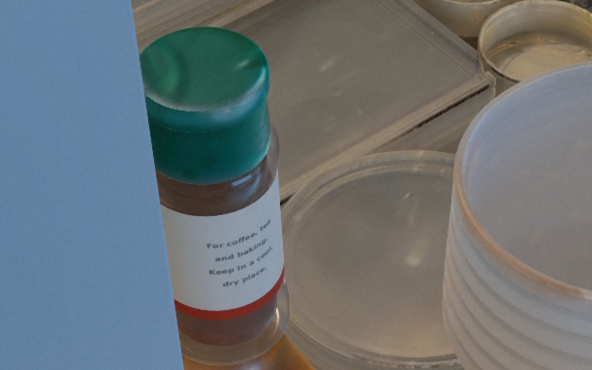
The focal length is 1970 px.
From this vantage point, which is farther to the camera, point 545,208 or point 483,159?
point 545,208

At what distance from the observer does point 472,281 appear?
66.1cm

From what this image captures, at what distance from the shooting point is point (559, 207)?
739mm

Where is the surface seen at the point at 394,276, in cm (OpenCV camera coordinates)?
(4.1, 3.8, 81.3)

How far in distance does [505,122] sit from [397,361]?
0.127m

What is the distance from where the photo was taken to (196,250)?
602 millimetres

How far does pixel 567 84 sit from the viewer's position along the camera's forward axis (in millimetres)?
702

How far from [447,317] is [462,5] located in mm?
266

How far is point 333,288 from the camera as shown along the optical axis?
2.660ft

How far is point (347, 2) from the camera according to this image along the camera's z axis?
0.951m

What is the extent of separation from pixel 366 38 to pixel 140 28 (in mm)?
106

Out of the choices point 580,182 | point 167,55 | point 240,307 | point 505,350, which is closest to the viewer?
point 167,55

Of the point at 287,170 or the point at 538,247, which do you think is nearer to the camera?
the point at 538,247

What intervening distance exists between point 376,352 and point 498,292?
14.4 centimetres

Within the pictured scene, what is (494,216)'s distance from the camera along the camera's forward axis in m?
0.721

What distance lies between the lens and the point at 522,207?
2.397 feet

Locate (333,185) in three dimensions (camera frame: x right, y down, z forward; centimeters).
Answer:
(1.6, 0.0, 85.2)

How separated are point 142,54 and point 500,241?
0.202 m

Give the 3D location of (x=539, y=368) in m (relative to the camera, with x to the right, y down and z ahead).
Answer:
(0.082, 0.062, 0.657)

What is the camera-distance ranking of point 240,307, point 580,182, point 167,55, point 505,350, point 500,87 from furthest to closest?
point 500,87 > point 580,182 > point 505,350 > point 240,307 > point 167,55

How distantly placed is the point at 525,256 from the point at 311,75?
0.659 ft

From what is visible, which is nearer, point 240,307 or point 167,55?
point 167,55

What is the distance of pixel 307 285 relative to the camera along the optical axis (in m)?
0.813
